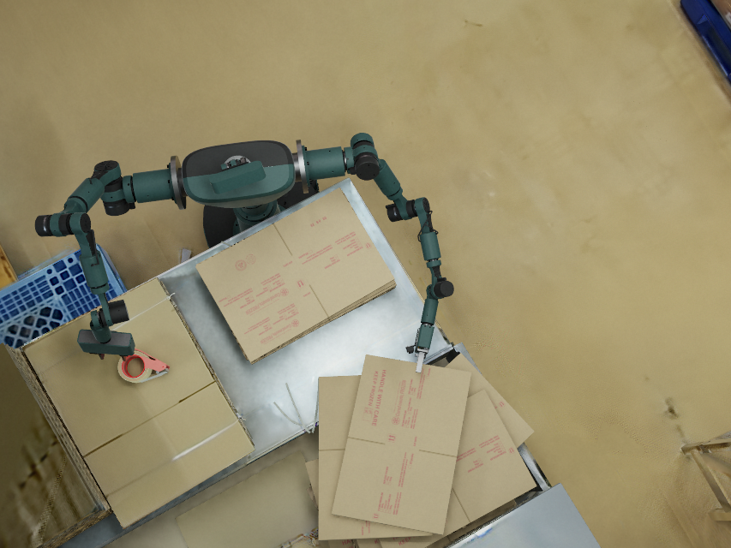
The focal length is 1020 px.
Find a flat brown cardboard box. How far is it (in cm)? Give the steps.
Position in the image: (429, 409)
Edges: (348, 434), (457, 453)
Span in pixels = √((457 - 348)² + (453 - 434)²) = 111 px
Real span ≈ 36.4 cm
Depth = focal length · real span / span in pixels = 1020 · 36.4 / 111 = 334.5 cm
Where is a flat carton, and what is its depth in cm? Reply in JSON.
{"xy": [333, 411], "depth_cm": 341.4}
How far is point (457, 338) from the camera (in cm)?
429.4
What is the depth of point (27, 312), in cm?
403.0
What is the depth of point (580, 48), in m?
4.624
